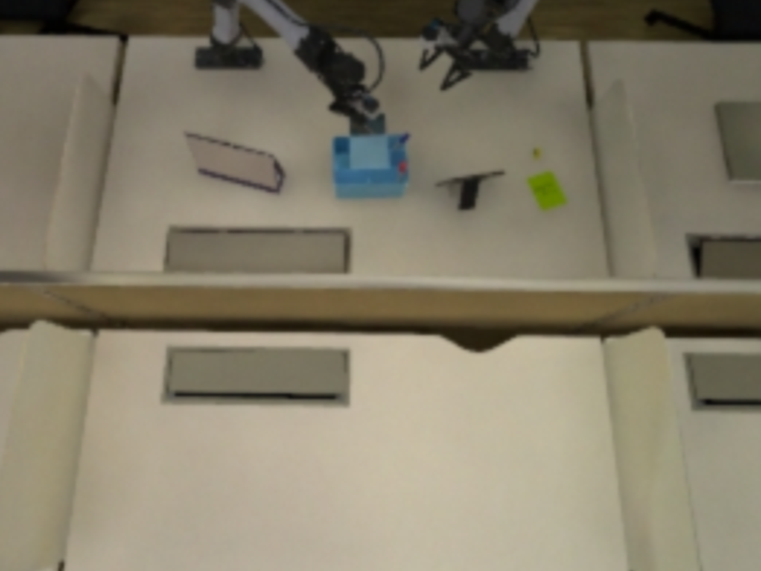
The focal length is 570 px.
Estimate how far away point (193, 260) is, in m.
1.523
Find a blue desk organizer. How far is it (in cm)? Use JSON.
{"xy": [360, 179], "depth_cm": 157.4}
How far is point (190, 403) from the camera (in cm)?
152.1
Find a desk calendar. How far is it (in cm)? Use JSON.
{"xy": [255, 167], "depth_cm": 149.7}
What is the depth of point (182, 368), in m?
1.549
